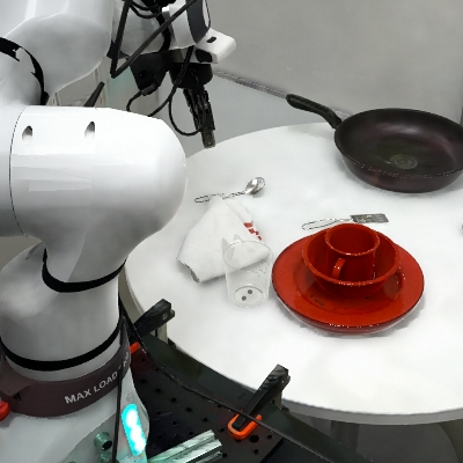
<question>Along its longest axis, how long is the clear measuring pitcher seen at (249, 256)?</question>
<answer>11 cm</answer>
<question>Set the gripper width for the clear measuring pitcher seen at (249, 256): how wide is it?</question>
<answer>7 cm</answer>
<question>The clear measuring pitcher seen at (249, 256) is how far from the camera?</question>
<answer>127 cm</answer>
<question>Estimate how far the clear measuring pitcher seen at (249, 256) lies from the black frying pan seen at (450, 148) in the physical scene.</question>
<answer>65 cm</answer>
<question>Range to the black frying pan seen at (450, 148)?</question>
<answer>170 cm</answer>
